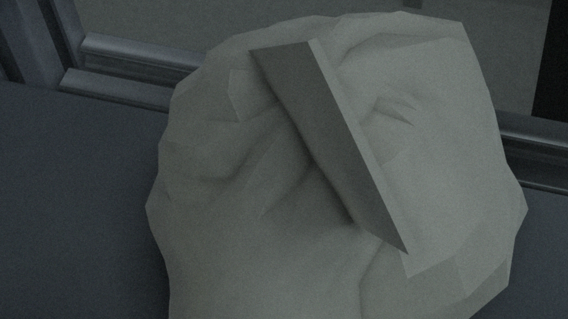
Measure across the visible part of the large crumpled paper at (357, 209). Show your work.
Physical span ≈ 9.4 cm
Edges: (156, 243), (518, 182)
Span in pixels = √((518 − 156)² + (243 − 182)²) = 367 px
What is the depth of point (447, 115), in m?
0.22
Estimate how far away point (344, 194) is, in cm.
19.2
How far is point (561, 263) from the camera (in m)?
0.28
